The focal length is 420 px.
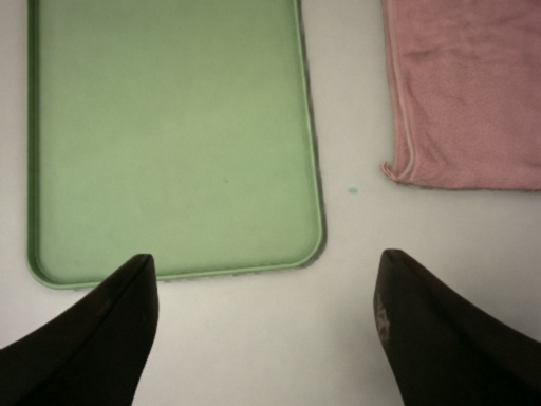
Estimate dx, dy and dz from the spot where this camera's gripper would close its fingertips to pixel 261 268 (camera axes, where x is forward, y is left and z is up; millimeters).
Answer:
(249, 7, -36)

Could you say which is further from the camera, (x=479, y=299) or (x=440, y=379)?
(x=479, y=299)

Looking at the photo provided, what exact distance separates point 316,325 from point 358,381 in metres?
0.061

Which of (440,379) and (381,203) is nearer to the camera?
(440,379)

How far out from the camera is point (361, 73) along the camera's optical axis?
425 millimetres

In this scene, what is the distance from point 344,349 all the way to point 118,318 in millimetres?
321

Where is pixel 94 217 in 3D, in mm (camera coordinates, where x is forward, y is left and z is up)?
(386, 161, -13)

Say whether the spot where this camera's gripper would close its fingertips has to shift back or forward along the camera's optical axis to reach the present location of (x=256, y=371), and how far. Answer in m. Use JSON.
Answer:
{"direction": "forward", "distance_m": 0.249}

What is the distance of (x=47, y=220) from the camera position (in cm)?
38.3

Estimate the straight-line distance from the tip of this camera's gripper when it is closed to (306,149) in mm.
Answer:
290

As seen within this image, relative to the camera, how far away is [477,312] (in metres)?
0.086

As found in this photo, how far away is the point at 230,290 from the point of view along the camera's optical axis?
38.3 cm

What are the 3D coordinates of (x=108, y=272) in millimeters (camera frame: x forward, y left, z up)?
(378, 145, -62)

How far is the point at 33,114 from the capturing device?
0.393 m

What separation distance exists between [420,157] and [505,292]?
5.96 inches

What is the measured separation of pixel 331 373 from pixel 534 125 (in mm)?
305

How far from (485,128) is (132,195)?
1.121ft

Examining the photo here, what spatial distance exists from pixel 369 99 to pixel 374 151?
0.175ft

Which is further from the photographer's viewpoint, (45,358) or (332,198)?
(332,198)

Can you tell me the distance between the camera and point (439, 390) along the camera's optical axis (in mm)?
84

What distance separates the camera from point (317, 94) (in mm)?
419

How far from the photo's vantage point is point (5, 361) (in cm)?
6.9

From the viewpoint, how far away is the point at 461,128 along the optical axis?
40.8 centimetres

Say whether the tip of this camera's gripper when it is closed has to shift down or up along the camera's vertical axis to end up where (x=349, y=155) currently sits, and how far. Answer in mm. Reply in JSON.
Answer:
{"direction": "up", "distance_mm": 67}

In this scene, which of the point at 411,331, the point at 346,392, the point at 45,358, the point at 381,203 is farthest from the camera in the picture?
the point at 381,203

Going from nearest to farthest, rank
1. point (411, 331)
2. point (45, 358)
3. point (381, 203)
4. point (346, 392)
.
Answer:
1. point (45, 358)
2. point (411, 331)
3. point (346, 392)
4. point (381, 203)

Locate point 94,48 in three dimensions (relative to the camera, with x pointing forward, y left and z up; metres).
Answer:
(0.413, 0.172, 0.151)
